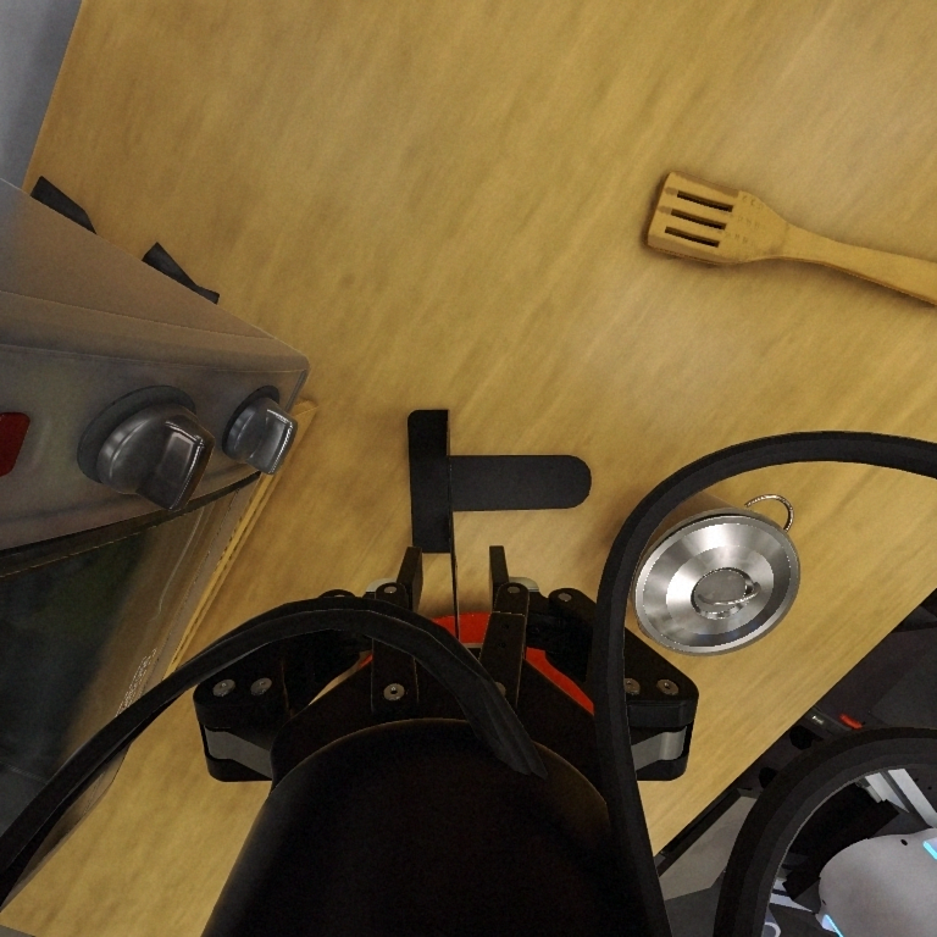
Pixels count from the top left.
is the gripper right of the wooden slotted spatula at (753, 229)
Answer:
No
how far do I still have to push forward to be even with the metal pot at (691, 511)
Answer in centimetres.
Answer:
9.6 cm
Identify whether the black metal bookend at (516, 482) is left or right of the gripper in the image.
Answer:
Right
